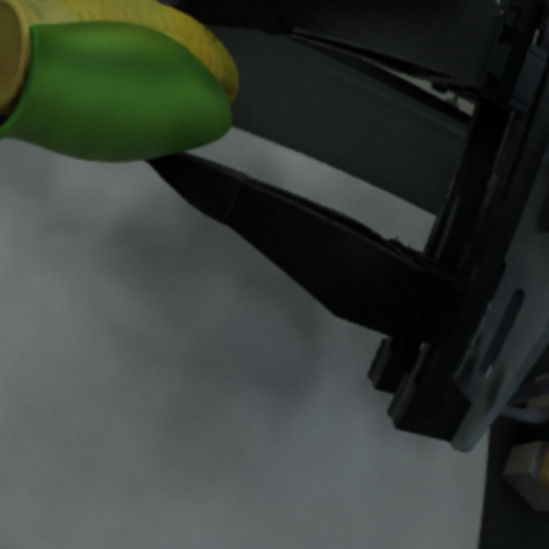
[request] What's the depth of the yellow corn at (x=7, y=70) in this frame?
[reply] 10.4 centimetres.
[request] At what distance from the camera does the surface at (x=272, y=165) appear?
[reply] 28.8 centimetres.
[request] distance from the green husk leaf at (x=109, y=73) to the yellow corn at (x=7, y=70)?
[reply] 2.1 centimetres.
[request] how far away is the surface at (x=87, y=68) from the camera in this shot
[reply] 10.9 centimetres.
